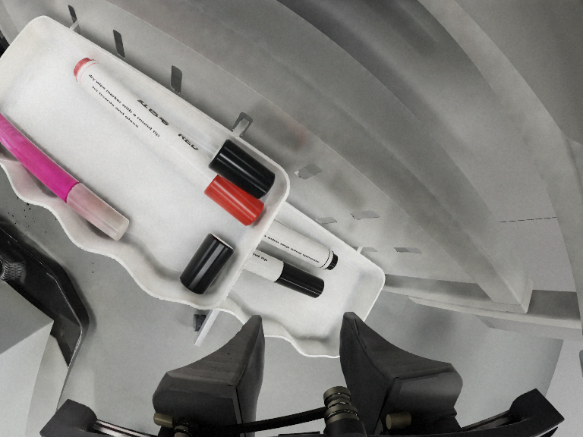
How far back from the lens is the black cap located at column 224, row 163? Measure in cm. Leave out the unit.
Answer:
12.4
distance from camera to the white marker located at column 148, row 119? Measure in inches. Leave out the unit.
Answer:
4.8
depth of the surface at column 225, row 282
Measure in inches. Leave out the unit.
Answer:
5.3
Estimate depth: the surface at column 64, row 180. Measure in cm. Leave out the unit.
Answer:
11.2
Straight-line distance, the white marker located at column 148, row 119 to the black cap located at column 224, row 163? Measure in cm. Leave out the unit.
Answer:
4.9
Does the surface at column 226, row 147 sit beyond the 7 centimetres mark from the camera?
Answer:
yes
